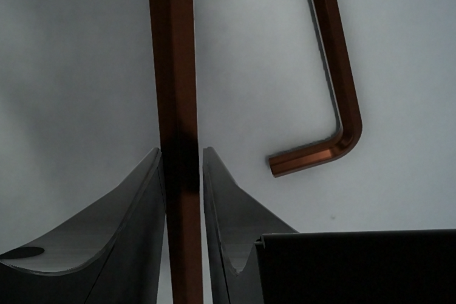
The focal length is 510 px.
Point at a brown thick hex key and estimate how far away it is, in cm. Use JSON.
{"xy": [164, 22], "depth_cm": 11.8}
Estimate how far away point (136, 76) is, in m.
0.19
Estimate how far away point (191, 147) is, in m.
0.14
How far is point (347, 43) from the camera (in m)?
0.19
